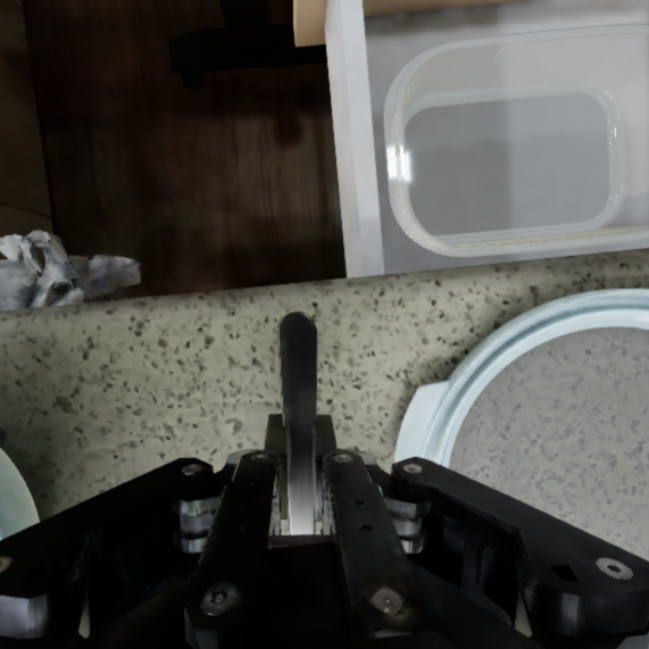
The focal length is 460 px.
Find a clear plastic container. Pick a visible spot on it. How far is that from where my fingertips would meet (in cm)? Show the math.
Where the fingertips would meet: pixel (299, 438), depth ≈ 17.5 cm
Clear plastic container: pixel (480, 127), depth ≈ 33.3 cm
Forward = object depth - fingertip depth = 33.3 - 17.5 = 15.8 cm
Right of the fingertips ≈ 13.1 cm
Down from the fingertips ≈ -18.4 cm
Straight-line distance = sqrt(forward^2 + right^2 + down^2) = sqrt(15.8^2 + 13.1^2 + (-18.4)^2) = 27.6 cm
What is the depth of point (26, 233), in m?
0.858
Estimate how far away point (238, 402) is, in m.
0.221
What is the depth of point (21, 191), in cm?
85.1
